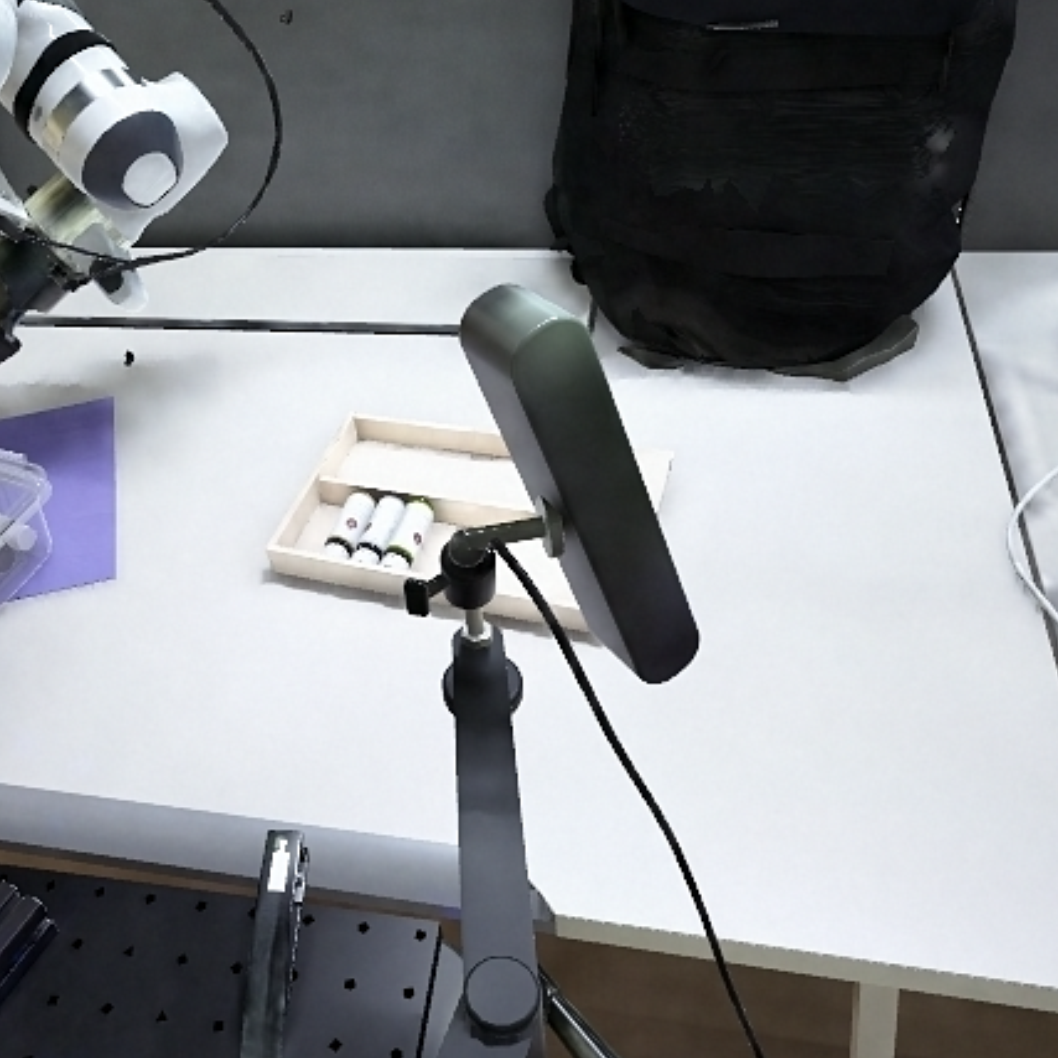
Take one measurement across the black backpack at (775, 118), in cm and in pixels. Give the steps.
Actual span ≈ 35.8 cm
Opposite edges: (562, 104), (985, 132)
Span in pixels = √((985 - 562)² + (132 - 104)²) = 424 px
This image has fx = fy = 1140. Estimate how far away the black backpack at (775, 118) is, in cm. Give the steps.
Distance = focal length × actual span / span in pixels = 1140 × 35.8 / 424 = 96.3 cm
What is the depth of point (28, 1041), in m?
0.566
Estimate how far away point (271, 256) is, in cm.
130.7
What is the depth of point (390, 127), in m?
1.211
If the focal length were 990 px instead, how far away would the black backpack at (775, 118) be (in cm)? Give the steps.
Distance = focal length × actual span / span in pixels = 990 × 35.8 / 424 = 83.6 cm
